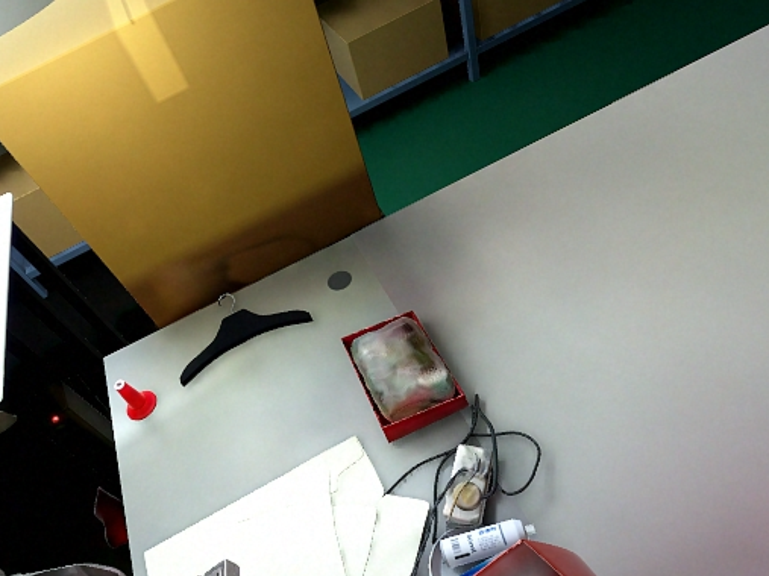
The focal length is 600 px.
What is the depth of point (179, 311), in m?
1.386
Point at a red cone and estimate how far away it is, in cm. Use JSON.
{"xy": [137, 403], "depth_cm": 121.6}
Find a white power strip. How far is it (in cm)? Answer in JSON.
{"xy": [487, 457], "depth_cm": 93.8}
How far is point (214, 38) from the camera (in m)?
1.013
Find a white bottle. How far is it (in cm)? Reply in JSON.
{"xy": [458, 554], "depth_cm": 85.3}
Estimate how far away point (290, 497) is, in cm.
101.2
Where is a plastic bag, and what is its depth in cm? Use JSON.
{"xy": [411, 369], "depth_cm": 103.2}
